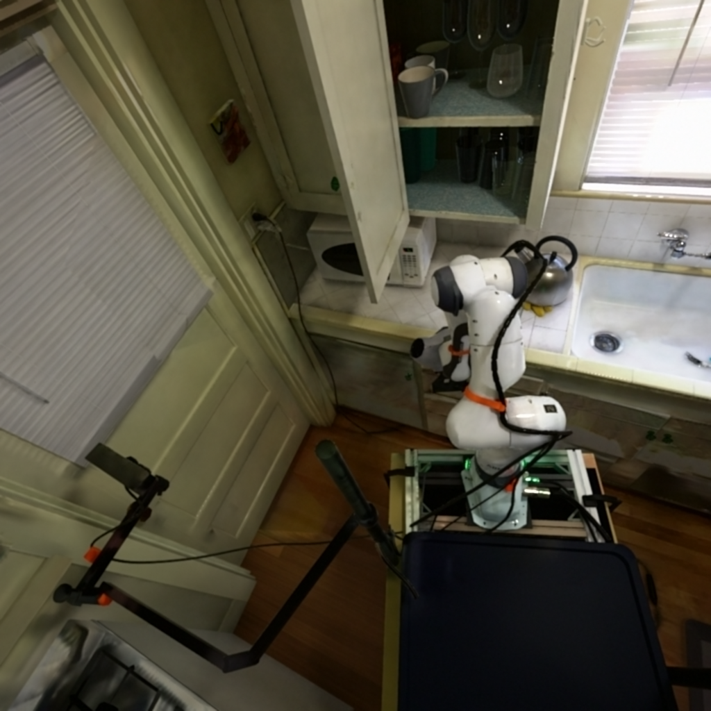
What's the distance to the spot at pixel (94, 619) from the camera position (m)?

1.17m.

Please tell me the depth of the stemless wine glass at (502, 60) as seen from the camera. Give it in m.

1.03m.

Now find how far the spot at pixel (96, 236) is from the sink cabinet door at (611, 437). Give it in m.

1.83m.

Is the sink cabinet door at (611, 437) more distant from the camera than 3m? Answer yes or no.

No.

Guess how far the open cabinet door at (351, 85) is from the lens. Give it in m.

0.85m.

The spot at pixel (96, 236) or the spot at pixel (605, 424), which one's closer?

The spot at pixel (96, 236).

